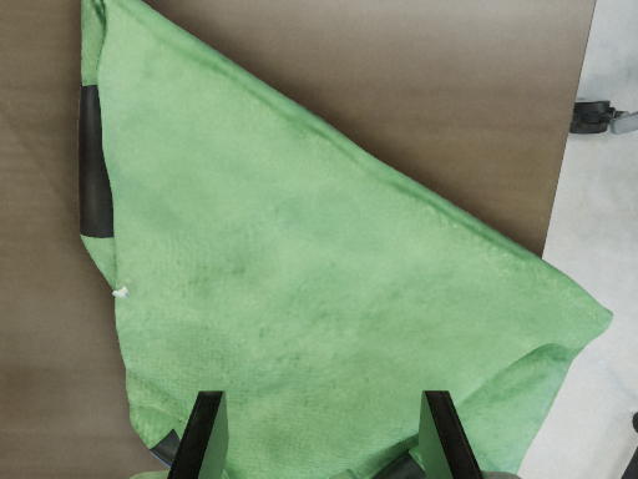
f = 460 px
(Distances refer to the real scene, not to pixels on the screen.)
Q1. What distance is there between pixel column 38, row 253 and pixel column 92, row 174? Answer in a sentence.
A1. In the real scene, pixel column 38, row 253 and pixel column 92, row 174 are separated by 0.045 metres, point to point.

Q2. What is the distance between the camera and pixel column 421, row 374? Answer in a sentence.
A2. From the lens, pixel column 421, row 374 is about 0.170 metres away.

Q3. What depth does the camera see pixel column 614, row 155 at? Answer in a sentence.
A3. Seen from the camera, pixel column 614, row 155 lies at a depth of 0.857 metres.

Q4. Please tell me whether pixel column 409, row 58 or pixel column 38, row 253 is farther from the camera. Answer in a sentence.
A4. In terms of distance to the camera, between pixel column 409, row 58 and pixel column 38, row 253 the larger belongs to pixel column 38, row 253.

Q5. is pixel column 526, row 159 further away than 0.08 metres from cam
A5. Yes

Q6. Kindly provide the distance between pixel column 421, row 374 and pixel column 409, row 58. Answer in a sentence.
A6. Going straight from pixel column 421, row 374 to pixel column 409, row 58 covers 0.111 metres.

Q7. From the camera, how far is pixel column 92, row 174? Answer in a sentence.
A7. In camera coordinates, pixel column 92, row 174 has a depth of 0.146 metres.

